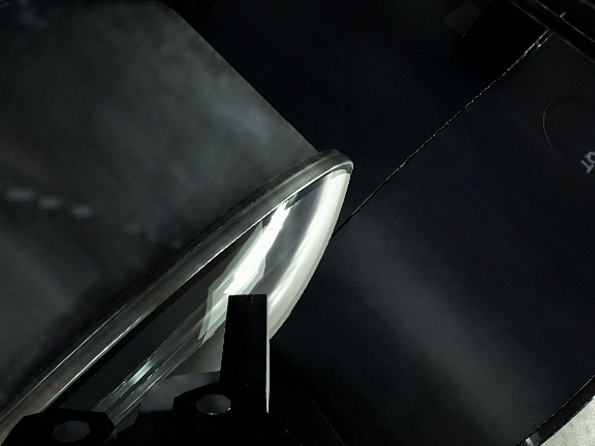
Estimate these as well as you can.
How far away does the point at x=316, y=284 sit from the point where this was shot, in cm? That's 41.8 centimeters.
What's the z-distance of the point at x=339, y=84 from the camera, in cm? Its depth is about 39.7 centimeters.
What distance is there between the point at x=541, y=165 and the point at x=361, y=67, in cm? They're about 9.8 centimeters apart.
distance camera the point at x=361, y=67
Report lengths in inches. The depth is 15.8 inches.
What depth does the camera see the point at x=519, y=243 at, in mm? 394 millimeters.
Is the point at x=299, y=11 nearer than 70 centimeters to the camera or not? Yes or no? Yes
